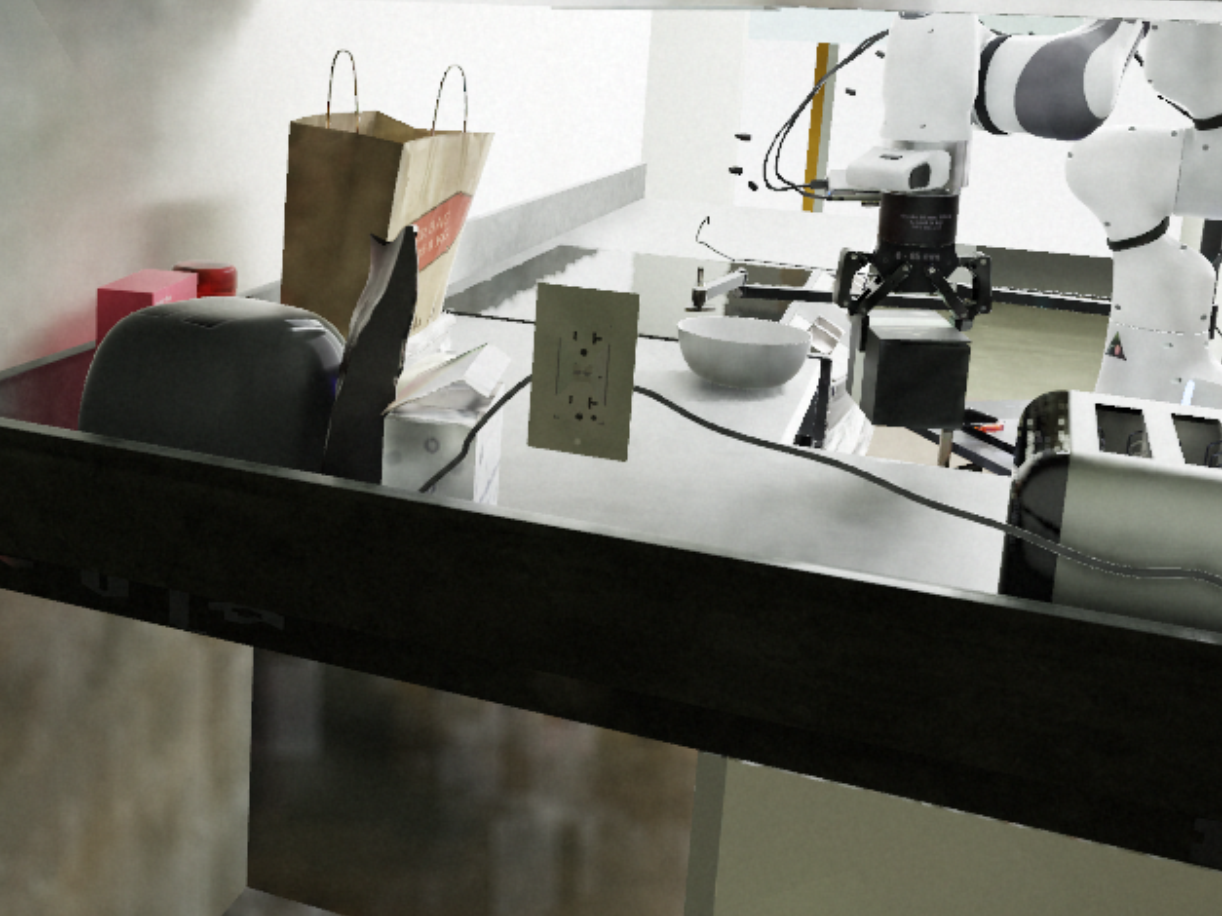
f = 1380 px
The depth of the black box at (x=928, y=349) is 1.32 metres.
The outlet has a width of 0.07 metres.
The actual length of the outlet is close to 0.11 metres.
Looking through the camera, the white bowl is about 1.70 metres away.
The direct distance between the white bowl at (x=741, y=365) and the outlet at (x=564, y=400) works out to 0.84 metres.
